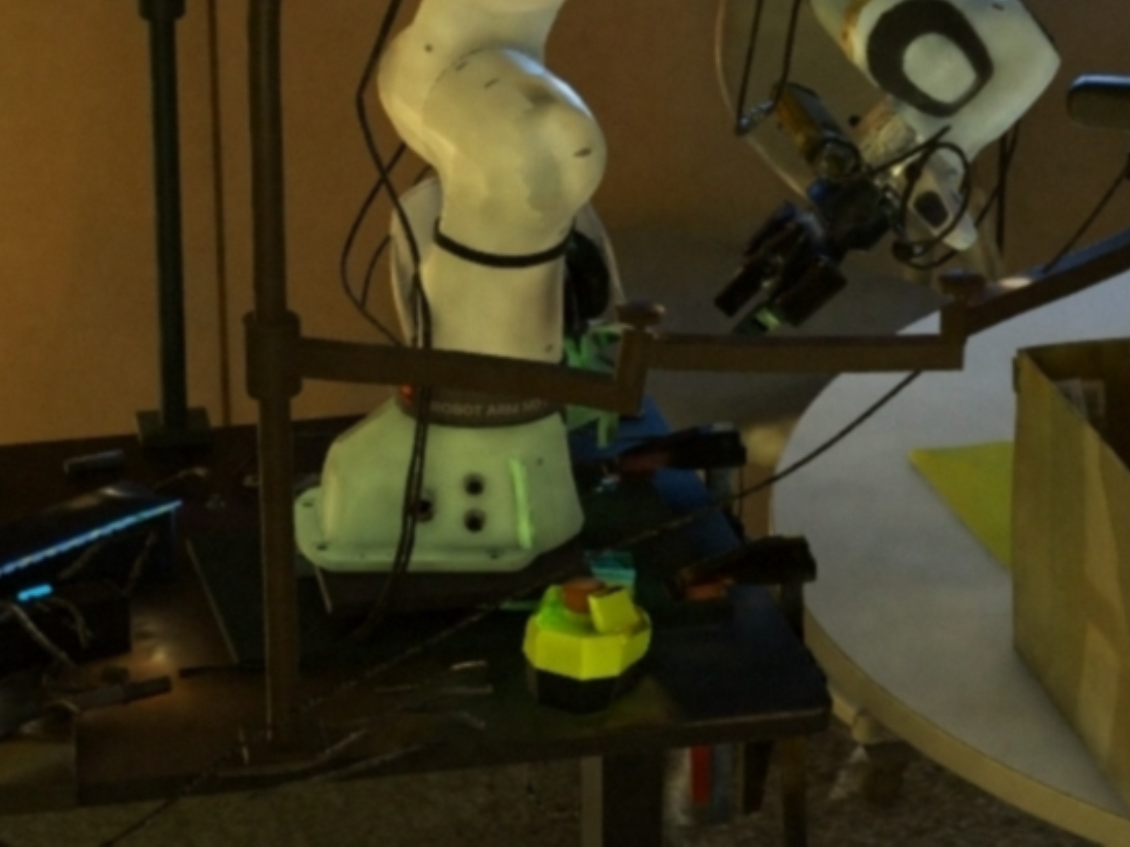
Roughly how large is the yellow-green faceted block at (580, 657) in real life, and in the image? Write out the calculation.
Physical span ≈ 9.9 cm
Endpoints: (564, 710), (604, 581)
Span in the image = √((604 − 564)² + (710 − 581)²) = 135 px
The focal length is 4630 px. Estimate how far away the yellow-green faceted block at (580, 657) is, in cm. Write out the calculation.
Depth = focal length × physical span / span in the image = 4630 × 9.9 / 135 = 339.5 cm
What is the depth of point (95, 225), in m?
5.09
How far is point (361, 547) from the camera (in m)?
3.52
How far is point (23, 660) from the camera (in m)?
3.42
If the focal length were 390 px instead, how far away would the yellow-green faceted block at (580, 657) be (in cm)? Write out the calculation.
Depth = focal length × physical span / span in the image = 390 × 9.9 / 135 = 28.6 cm
